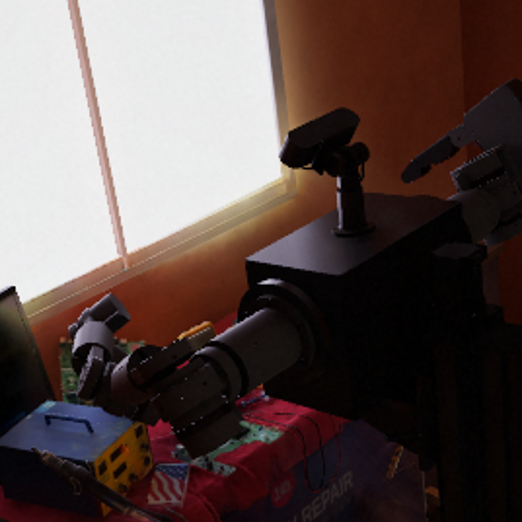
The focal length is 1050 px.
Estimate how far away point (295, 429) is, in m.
2.248
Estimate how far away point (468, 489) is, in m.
1.622
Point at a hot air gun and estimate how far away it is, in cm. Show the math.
Pixel: (115, 499)
Opposite edges: (31, 446), (128, 511)
Span in the image = √((128 − 31)² + (511 − 446)²) = 117 px
Physical span ≈ 22.2 cm
Distance from the camera = focal length × physical span / span in the image = 1050 × 22.2 / 117 = 199.2 cm
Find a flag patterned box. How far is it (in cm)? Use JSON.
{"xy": [162, 485], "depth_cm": 209.2}
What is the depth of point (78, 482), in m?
1.957
